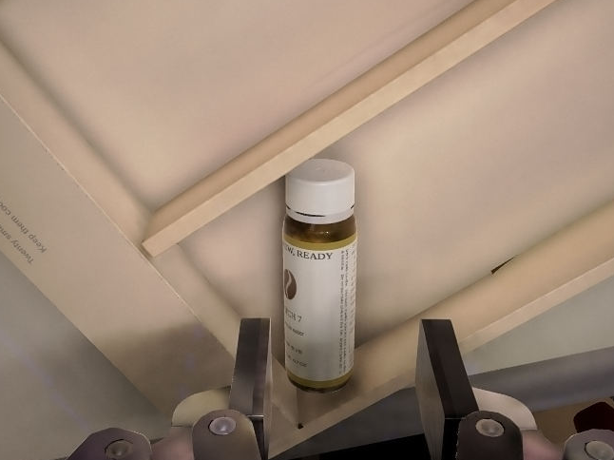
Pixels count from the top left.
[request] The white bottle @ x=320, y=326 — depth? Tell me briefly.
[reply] Looks like 24.1 cm.
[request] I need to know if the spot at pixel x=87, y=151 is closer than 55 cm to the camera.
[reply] Yes.
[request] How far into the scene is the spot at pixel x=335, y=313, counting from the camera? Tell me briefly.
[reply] The depth is 24.0 cm.
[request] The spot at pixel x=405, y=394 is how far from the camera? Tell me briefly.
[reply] 28.8 cm from the camera.
